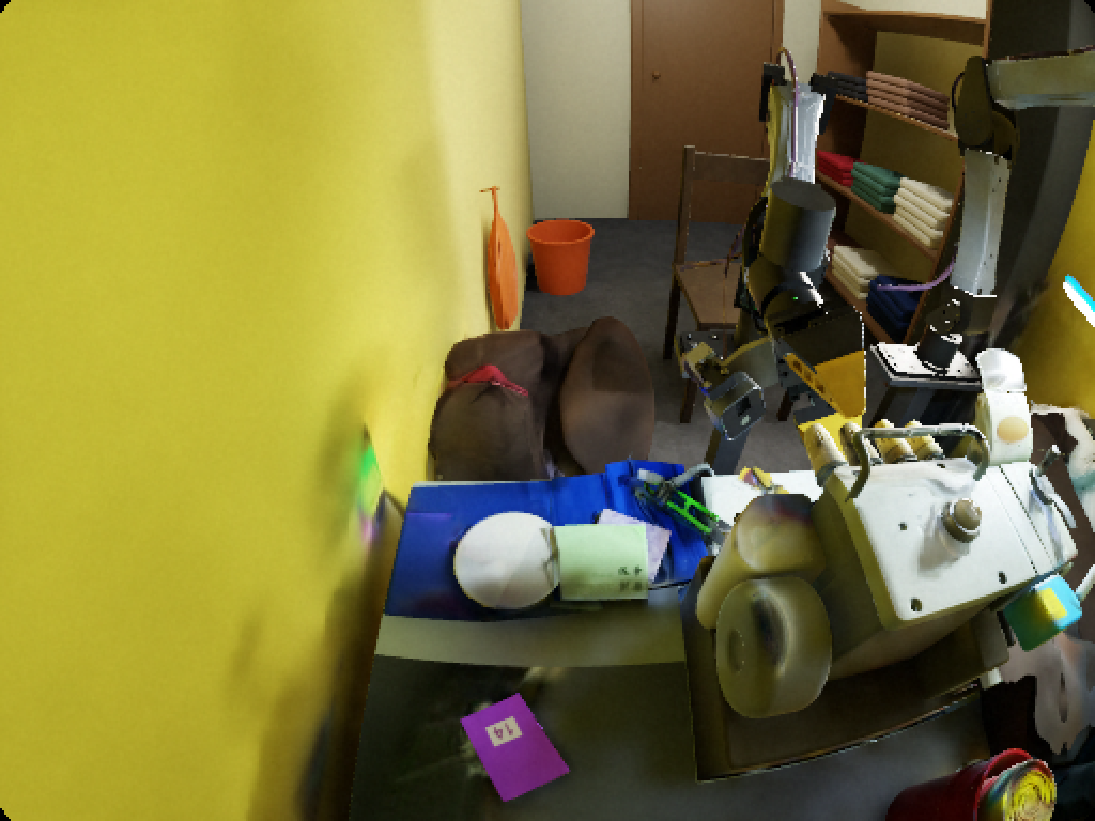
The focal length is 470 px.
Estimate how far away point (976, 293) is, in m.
0.420
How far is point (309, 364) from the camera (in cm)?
34.5
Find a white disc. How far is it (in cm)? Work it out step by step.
Pixel: (490, 550)
Opposite edges: (453, 569), (558, 554)
Size in the image = sqrt((558 - 453)**2 + (569 - 554)**2) = 106 px
True size ~ 9.2 cm
Distance = focal length * true size / size in the image = 470 * 9.2 / 106 = 40.8 cm
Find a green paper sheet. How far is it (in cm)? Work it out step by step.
Pixel: (612, 550)
Opposite edges: (558, 562), (648, 562)
Size in the image = 648 - 558 = 90 px
True size ~ 7.6 cm
Distance = focal length * true size / size in the image = 470 * 7.6 / 90 = 39.7 cm
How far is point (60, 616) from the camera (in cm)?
10.3
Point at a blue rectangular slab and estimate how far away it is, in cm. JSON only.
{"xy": [413, 597], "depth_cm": 37.4}
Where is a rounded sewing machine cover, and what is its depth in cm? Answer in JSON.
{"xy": [788, 676], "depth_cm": 17.9}
